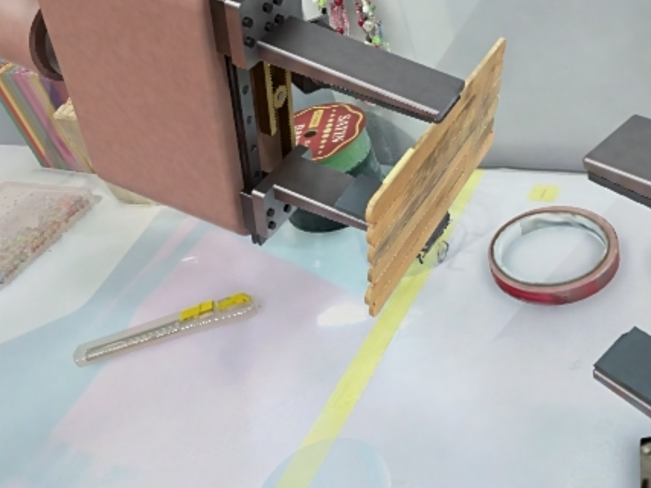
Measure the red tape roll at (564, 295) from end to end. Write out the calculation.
True span ~ 8.3 cm
Edges: (489, 262), (618, 248)
Apparent span = sqrt((618 - 489)**2 + (262 - 248)**2) = 130 px
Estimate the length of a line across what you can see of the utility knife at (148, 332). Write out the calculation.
True span ~ 13.6 cm
Edges: (73, 354), (257, 301)
Apparent span = sqrt((257 - 73)**2 + (354 - 301)**2) = 191 px
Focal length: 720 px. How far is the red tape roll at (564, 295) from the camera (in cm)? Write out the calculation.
Depth = focal length * true span / apparent span = 720 * 8.3 / 130 = 46.0 cm
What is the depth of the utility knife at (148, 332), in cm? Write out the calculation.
Depth = focal length * true span / apparent span = 720 * 13.6 / 191 = 51.3 cm
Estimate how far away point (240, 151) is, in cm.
30.1
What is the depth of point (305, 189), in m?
0.308
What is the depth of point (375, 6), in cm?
52.6
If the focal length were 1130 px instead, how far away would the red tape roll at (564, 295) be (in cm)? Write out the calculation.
Depth = focal length * true span / apparent span = 1130 * 8.3 / 130 = 72.1 cm
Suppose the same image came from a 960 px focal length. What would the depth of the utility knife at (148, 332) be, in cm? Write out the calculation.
Depth = focal length * true span / apparent span = 960 * 13.6 / 191 = 68.4 cm
